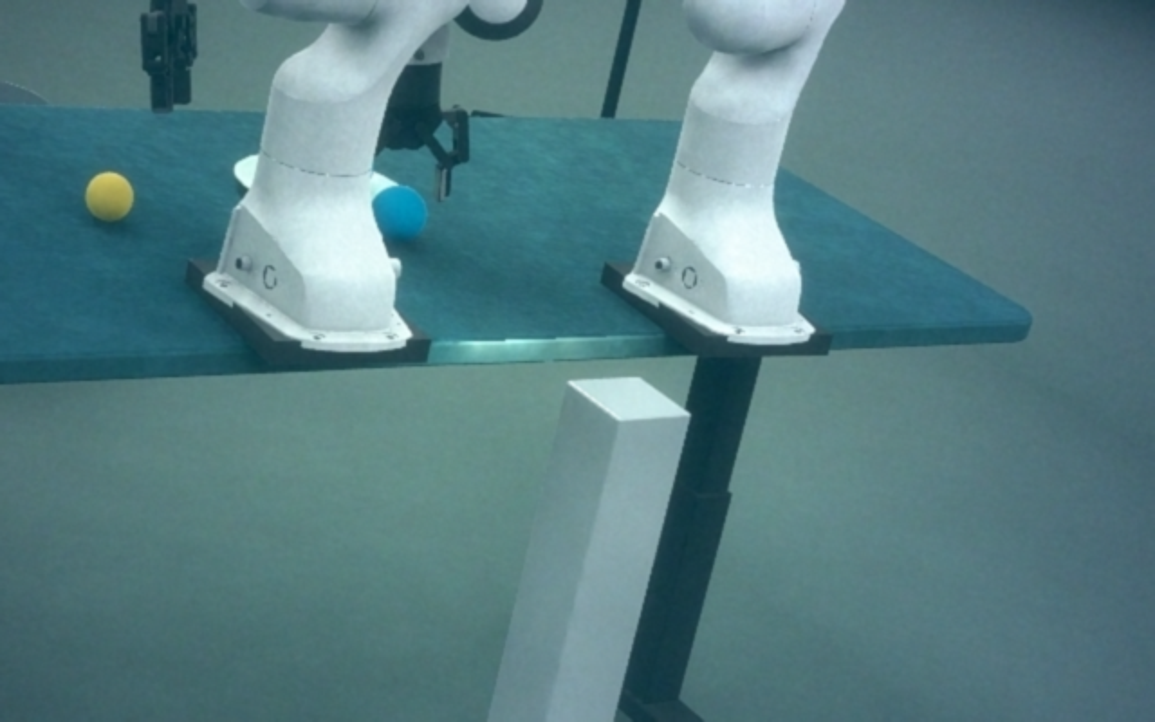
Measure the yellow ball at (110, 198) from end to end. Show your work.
Actual size ~ 5.0 cm
Edge pixels: (110, 173), (110, 222)
Size in the image = 222 - 173 = 49 px
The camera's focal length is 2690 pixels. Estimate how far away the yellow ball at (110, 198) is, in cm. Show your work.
Depth = focal length * actual size / size in the image = 2690 * 5.0 / 49 = 274.5 cm
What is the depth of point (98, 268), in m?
2.674
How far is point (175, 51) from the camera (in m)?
2.769
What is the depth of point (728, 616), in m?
3.947
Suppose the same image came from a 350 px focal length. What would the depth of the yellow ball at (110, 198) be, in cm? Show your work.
Depth = focal length * actual size / size in the image = 350 * 5.0 / 49 = 35.7 cm
